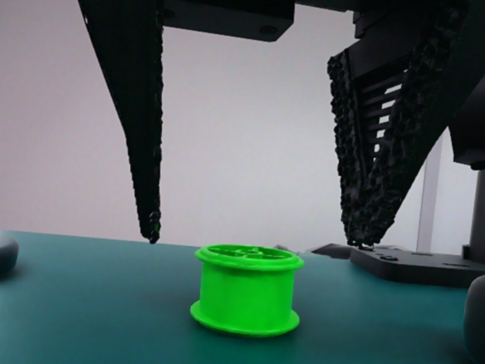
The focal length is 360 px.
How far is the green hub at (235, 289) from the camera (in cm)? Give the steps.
True span ≈ 2.7 cm
Opposite edges: (201, 286), (292, 295)
Apparent span = √((292 - 201)² + (295 - 286)²) = 91 px
Distance from the camera = focal length · true span / apparent span = 360 · 2.7 / 91 = 10.7 cm
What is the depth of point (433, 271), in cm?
19.1
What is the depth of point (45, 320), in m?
0.102
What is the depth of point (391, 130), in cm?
11.1
